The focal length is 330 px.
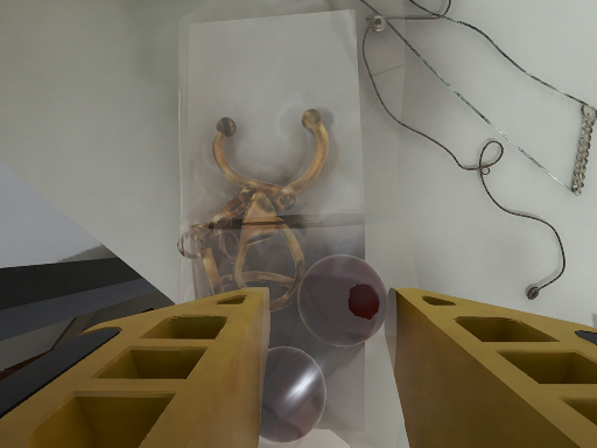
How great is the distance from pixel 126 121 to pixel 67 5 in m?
0.068

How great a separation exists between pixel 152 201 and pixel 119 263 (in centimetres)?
31.6

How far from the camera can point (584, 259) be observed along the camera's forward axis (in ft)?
0.480

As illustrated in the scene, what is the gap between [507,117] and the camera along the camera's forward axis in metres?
0.151

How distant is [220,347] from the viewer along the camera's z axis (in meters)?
0.047

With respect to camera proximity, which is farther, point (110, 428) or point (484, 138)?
point (484, 138)

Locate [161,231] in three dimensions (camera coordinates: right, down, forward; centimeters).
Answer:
(-6.5, 0.4, 15.7)

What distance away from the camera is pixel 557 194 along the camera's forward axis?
148mm

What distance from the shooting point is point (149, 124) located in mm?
160

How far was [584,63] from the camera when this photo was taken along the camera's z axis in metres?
0.150

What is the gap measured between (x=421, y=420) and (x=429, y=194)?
109mm

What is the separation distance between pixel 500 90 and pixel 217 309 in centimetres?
16.0

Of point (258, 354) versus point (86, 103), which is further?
point (86, 103)

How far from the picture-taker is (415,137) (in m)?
0.153

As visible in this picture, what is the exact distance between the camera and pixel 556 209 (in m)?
0.148

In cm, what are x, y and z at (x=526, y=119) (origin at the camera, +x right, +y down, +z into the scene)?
(10.4, -4.7, 15.0)

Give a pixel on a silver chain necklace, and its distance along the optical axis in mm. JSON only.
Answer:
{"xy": [576, 186], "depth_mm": 146}

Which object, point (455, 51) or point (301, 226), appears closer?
point (301, 226)
